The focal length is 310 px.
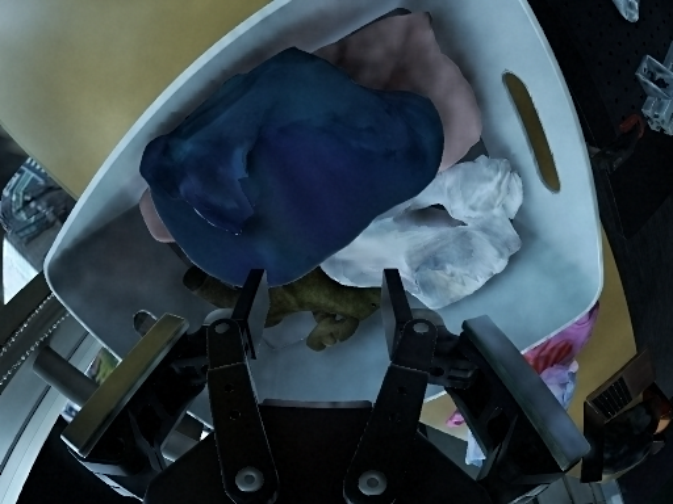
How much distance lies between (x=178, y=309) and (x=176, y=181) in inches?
7.45

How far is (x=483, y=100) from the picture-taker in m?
0.224

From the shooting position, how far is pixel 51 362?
0.224 meters

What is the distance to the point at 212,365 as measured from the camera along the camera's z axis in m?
0.084

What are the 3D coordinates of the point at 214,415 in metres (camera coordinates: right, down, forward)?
(-0.029, 0.040, 0.065)

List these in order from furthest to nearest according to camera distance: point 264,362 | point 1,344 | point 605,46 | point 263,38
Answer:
1. point 264,362
2. point 605,46
3. point 1,344
4. point 263,38

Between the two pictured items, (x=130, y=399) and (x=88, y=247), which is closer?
(x=130, y=399)

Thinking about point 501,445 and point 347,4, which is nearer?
point 501,445

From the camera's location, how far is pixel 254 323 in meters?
0.117

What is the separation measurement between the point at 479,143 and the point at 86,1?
1.563ft

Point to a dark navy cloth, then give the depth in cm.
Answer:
(279,183), 17.7 cm

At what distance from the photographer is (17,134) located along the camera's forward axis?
25.8 cm

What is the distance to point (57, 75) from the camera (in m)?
0.231

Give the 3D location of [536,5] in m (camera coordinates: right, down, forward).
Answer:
(0.201, -0.247, 0.200)

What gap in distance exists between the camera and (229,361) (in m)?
0.086

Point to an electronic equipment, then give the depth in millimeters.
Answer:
(615, 387), 535 millimeters

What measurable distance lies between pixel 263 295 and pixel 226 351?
4.7 centimetres

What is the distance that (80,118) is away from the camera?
10.35 inches

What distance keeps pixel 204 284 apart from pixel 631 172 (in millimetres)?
546
